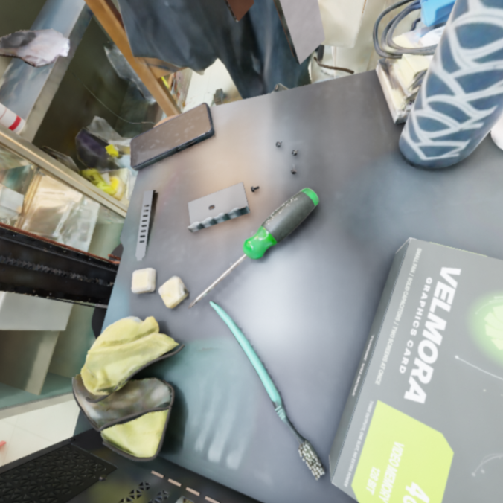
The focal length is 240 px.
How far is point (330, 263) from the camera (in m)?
0.271
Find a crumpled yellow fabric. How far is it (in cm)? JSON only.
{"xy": [111, 401], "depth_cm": 27.1}
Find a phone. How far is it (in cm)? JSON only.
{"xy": [157, 143], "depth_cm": 42.4}
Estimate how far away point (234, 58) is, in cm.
66.6
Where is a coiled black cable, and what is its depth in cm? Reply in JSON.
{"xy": [428, 50], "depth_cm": 24.9}
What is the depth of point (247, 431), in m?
0.246
